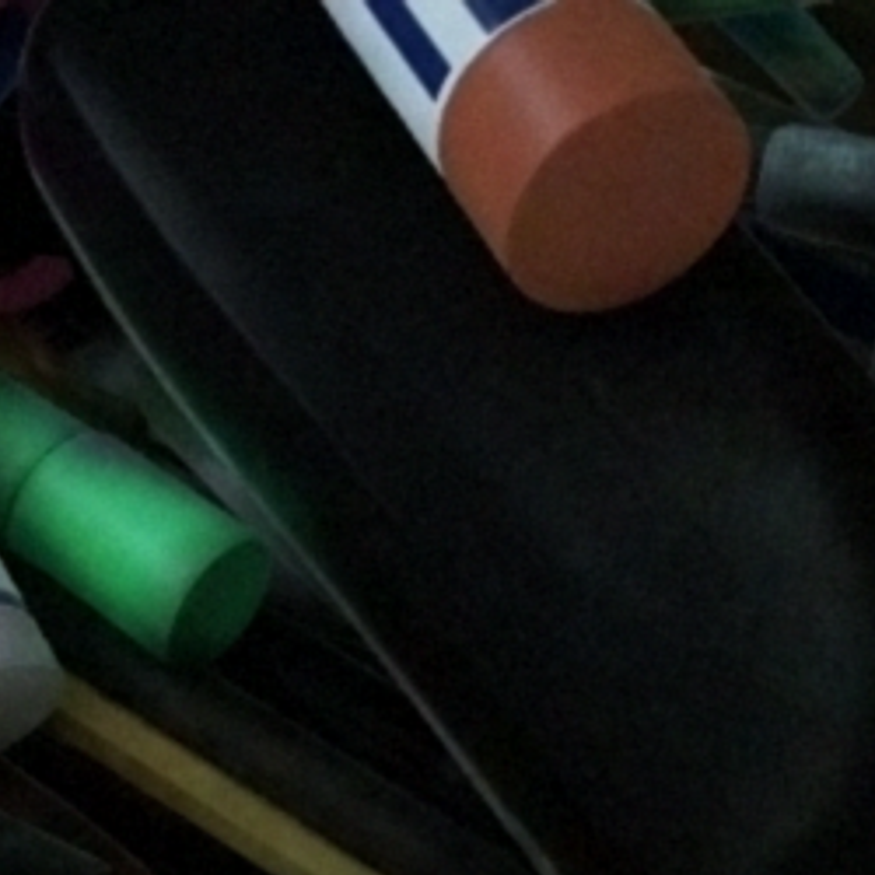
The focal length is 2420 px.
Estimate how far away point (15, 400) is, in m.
0.299
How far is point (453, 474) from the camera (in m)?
0.258
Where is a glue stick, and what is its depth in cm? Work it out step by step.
Pixel: (565, 127)
Edge pixels: (442, 178), (668, 24)
Apparent span = √((668 − 442)² + (178 − 24)²) = 273 px
True span ≈ 2.8 cm
Depth = focal length × true span / apparent span = 2420 × 2.8 / 273 = 24.8 cm
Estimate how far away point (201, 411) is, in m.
0.277
